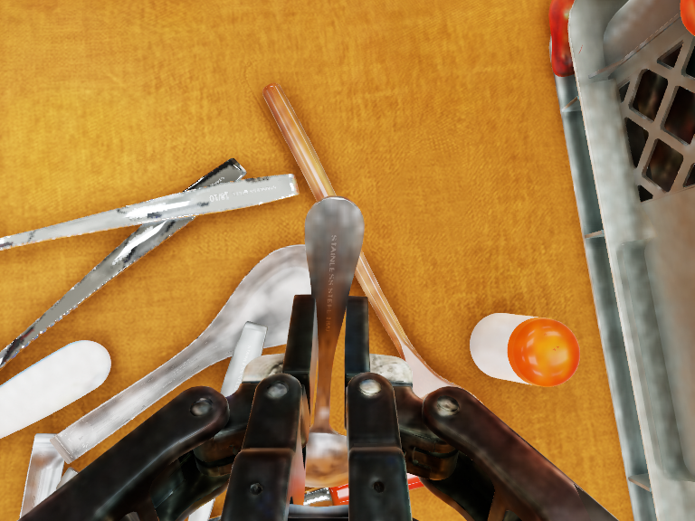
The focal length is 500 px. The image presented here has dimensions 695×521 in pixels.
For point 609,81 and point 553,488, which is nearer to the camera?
point 553,488

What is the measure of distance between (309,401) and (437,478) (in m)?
0.039

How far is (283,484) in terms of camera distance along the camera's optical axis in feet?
0.325

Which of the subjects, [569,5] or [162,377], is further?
[569,5]

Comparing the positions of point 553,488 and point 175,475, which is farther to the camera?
point 175,475

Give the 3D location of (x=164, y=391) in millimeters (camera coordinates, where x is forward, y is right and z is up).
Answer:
(237, -87, -62)

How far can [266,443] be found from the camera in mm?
112

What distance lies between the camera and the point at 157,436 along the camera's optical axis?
0.372 feet

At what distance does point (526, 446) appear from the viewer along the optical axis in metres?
0.111

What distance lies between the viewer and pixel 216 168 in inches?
10.06

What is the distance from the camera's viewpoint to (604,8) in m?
0.264

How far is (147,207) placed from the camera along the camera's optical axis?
24.0 centimetres

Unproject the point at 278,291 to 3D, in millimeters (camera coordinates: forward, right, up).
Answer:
(251, -35, -16)

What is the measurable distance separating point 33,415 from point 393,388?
0.601ft

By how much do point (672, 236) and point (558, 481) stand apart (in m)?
0.172

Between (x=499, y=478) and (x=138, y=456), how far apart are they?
0.078 metres

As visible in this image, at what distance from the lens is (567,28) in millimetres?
275
